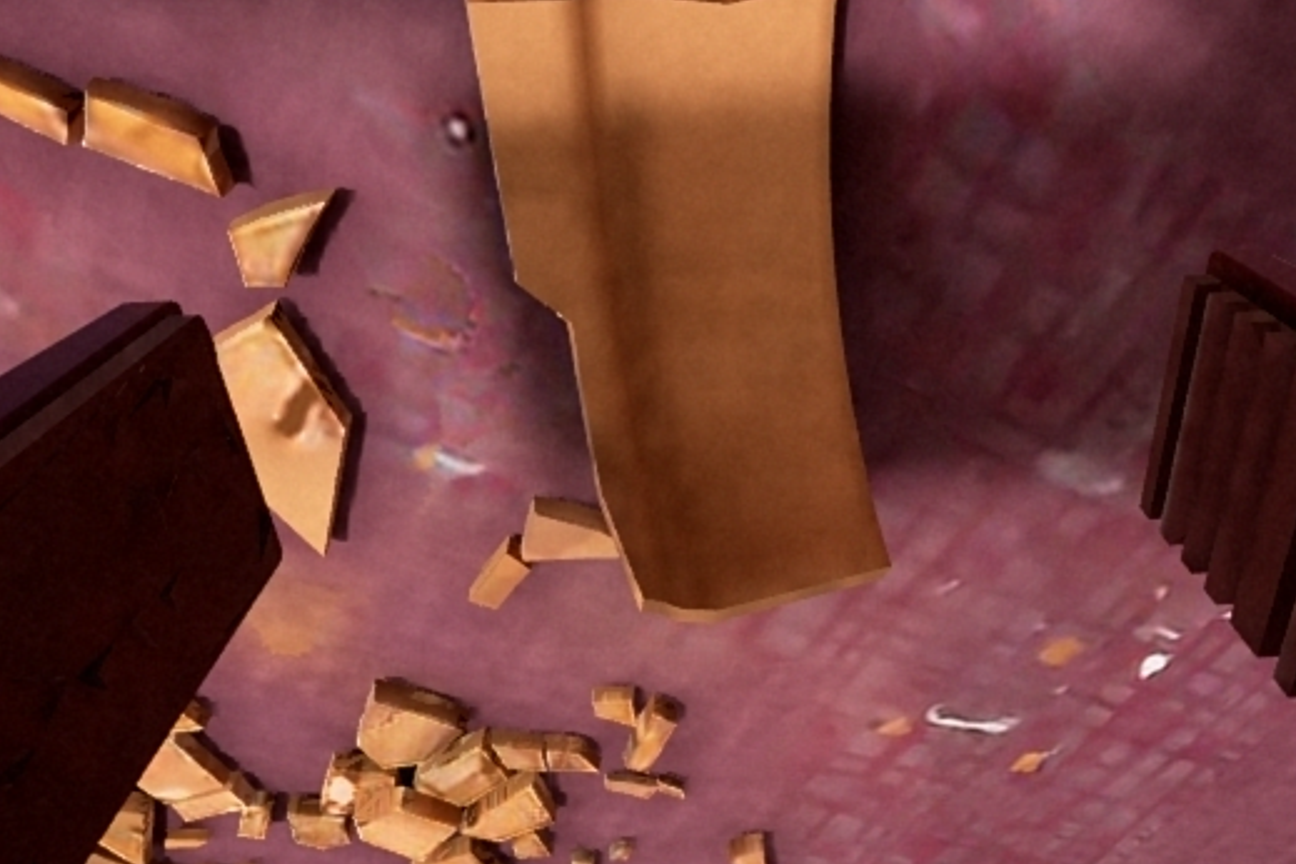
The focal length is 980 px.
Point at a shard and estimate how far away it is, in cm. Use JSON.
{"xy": [400, 735], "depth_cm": 15.4}
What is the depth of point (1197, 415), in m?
0.072
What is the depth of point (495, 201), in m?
0.108
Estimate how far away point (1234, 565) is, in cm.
6.9
